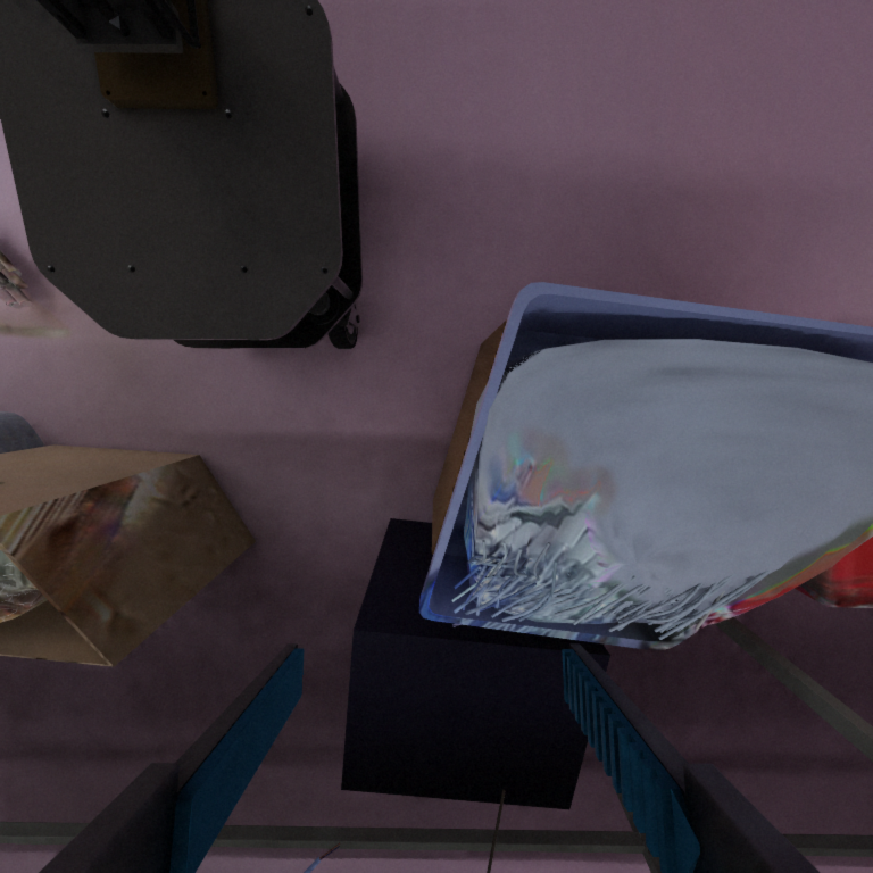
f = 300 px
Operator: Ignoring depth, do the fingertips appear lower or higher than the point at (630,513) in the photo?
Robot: lower
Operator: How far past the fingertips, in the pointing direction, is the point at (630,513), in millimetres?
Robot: 338 millimetres
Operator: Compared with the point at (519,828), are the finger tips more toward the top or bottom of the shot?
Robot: top
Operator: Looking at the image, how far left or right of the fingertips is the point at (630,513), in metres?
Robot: 0.290 metres right
